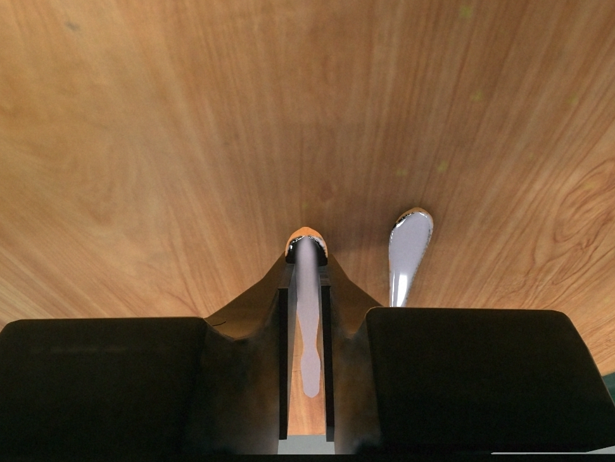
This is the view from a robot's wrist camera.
| depth excess of the surface at 465,248 over the surface at 266,355 | 8 cm |
| depth to the surface at 354,90 | 10 cm |
| the surface at 144,96 camera distance | 10 cm |
| range to the surface at 496,184 | 13 cm |
| depth to the surface at 490,320 | 4 cm |
| camera range to the surface at 125,180 | 13 cm |
